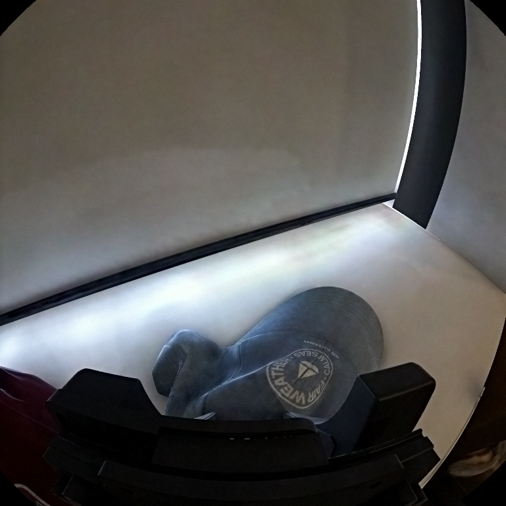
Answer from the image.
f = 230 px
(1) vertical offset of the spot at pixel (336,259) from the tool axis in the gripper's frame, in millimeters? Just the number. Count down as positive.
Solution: -62
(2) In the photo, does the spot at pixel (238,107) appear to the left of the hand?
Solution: Yes.
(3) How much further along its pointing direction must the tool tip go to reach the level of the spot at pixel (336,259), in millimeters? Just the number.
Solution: 240
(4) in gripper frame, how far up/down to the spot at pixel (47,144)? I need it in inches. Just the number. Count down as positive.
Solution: -8.2
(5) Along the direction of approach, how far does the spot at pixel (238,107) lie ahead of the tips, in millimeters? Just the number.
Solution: 132
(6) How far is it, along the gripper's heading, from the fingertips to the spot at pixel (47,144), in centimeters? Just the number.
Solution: 4.9
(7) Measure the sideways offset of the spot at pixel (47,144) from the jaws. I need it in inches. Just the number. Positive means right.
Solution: -7.5
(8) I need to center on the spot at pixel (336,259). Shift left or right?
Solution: right
